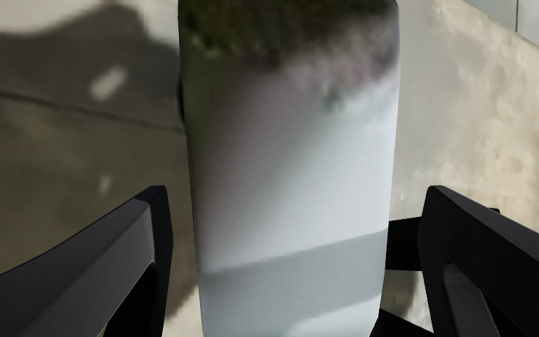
the surface at column 511, row 322 depth estimate - 12.4 cm
the surface at column 388, row 318 depth estimate - 12.3 cm
L/R offset from the jaws to the surface at column 388, row 318 - right 2.4 cm
left or right from the fingertips to the surface at column 511, row 322 - right
